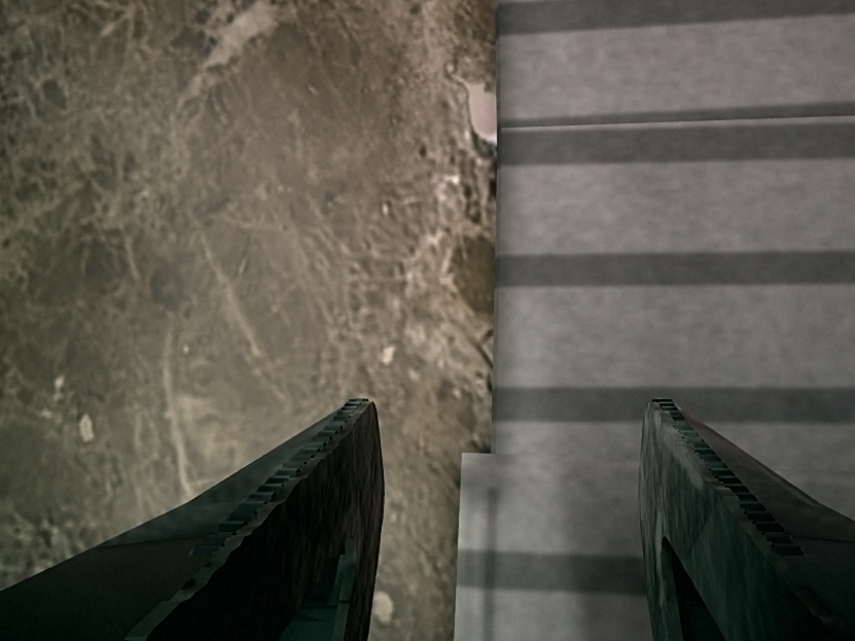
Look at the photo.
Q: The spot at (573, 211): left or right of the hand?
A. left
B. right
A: B
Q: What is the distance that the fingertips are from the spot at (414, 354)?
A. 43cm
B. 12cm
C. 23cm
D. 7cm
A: D
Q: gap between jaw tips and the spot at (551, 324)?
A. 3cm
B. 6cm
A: B
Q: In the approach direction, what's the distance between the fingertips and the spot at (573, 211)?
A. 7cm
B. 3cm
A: A
